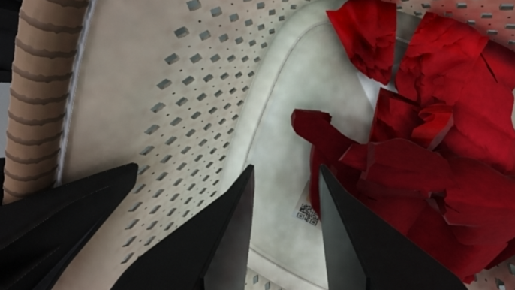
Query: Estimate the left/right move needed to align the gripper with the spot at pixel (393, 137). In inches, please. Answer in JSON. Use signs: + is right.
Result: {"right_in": 2.7}
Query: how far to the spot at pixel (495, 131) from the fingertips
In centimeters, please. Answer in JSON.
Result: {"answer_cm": 11.5}
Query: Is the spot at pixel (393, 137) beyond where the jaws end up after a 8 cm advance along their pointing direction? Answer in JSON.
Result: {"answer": false}
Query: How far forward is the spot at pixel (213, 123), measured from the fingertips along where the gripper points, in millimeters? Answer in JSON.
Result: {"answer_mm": 62}
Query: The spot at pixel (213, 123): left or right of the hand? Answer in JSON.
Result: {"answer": "left"}
